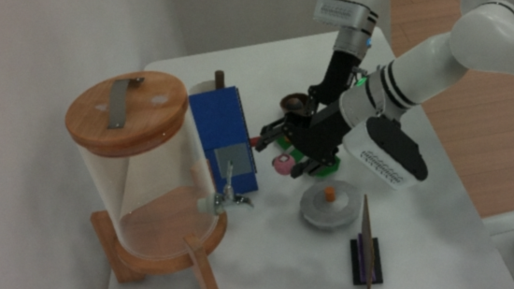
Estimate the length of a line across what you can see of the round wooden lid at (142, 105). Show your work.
Actual size ≈ 14.8 cm
Opposite edges: (68, 130), (186, 91)
Size in the image = √((186 − 68)² + (130 − 91)²) = 124 px
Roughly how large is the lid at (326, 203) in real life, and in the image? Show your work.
Actual size ≈ 10.3 cm
Opposite edges: (299, 203), (361, 203)
Size in the image = 361 − 299 = 62 px
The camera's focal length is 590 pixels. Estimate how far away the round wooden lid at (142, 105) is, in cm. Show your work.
Depth = focal length × actual size / size in the image = 590 × 14.8 / 124 = 70.4 cm
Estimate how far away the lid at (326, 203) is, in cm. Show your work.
Depth = focal length × actual size / size in the image = 590 × 10.3 / 62 = 98.0 cm
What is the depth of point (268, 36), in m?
2.257
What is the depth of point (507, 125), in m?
2.295
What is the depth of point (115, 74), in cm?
119.4
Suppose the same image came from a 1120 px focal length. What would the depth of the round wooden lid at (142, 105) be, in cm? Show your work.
Depth = focal length × actual size / size in the image = 1120 × 14.8 / 124 = 133.7 cm
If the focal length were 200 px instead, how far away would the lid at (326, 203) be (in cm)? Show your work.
Depth = focal length × actual size / size in the image = 200 × 10.3 / 62 = 33.2 cm
